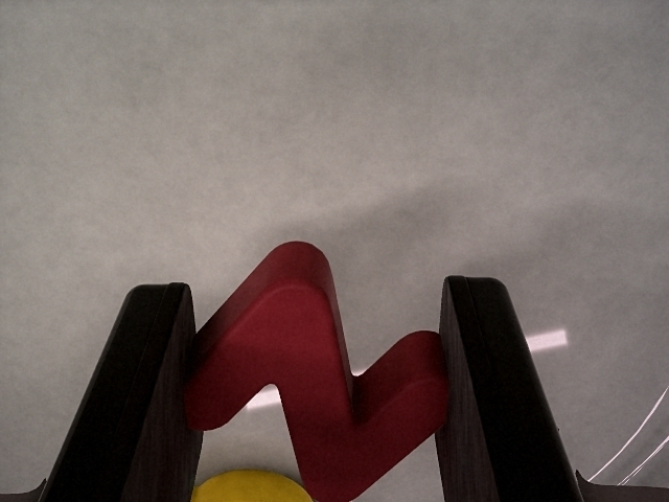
The spot at pixel 136,453 and the spot at pixel 440,449: which is further from the camera? Answer in a sentence.
=> From the camera's viewpoint, the farther of the spot at pixel 136,453 and the spot at pixel 440,449 is the spot at pixel 440,449.
The dark red letter at 386,405 and the spot at pixel 540,111: which is further from the camera? Answer in a sentence.
=> From the camera's viewpoint, the farther of the dark red letter at 386,405 and the spot at pixel 540,111 is the spot at pixel 540,111.
The spot at pixel 386,452 and the spot at pixel 236,89: which is further from the camera? Answer in a sentence.
=> From the camera's viewpoint, the farther of the spot at pixel 386,452 and the spot at pixel 236,89 is the spot at pixel 236,89.
